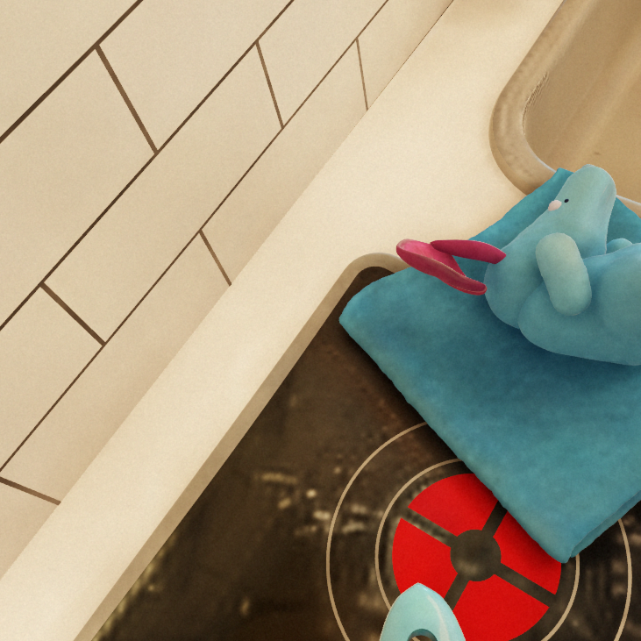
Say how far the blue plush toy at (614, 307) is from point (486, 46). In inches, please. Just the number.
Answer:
6.7
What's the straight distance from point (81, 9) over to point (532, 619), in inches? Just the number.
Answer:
7.7
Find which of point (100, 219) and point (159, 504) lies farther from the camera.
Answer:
point (159, 504)
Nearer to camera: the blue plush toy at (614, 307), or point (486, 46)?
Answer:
blue plush toy at (614, 307)
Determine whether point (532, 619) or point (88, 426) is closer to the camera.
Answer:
point (532, 619)
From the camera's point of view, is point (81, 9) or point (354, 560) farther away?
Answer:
point (354, 560)
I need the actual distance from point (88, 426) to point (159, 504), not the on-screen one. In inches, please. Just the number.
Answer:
1.4
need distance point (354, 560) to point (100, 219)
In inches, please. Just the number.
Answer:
4.9
